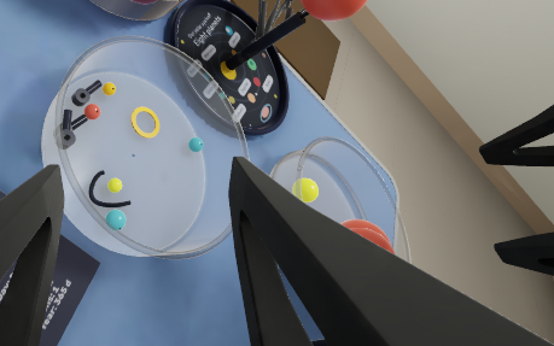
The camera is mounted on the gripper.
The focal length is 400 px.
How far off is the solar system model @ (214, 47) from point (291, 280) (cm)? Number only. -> 27.2
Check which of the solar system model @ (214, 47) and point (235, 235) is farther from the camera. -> solar system model @ (214, 47)
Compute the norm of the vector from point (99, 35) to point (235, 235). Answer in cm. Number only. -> 18.9
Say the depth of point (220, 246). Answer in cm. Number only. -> 26.3
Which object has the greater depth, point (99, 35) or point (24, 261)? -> point (99, 35)
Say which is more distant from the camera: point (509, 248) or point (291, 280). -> point (509, 248)
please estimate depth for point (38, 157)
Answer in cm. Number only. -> 17.8
